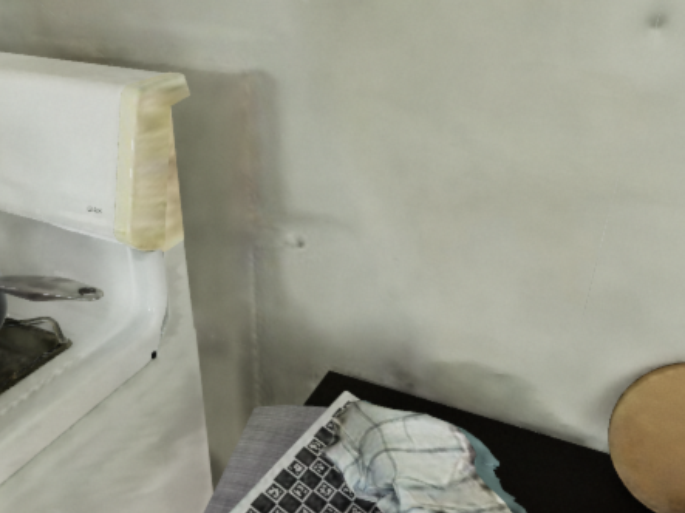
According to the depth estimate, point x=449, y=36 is 0.701 m from the camera.
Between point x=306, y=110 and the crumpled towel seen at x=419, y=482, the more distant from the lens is point x=306, y=110.
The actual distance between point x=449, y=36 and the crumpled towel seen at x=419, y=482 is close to 0.466 m.
